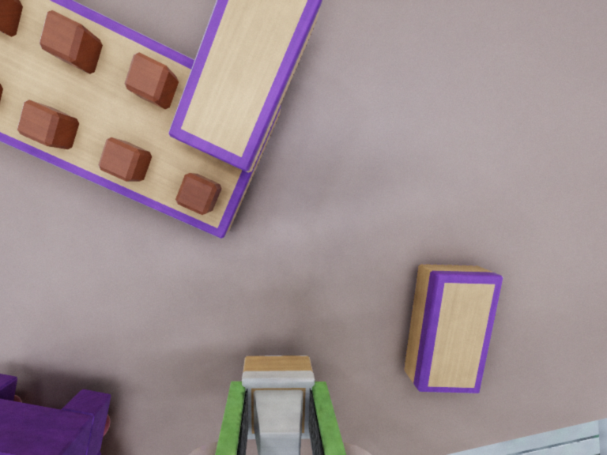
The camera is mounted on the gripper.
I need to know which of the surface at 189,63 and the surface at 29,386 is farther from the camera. the surface at 29,386
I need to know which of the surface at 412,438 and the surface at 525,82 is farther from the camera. the surface at 412,438
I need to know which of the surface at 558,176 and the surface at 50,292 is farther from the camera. the surface at 558,176
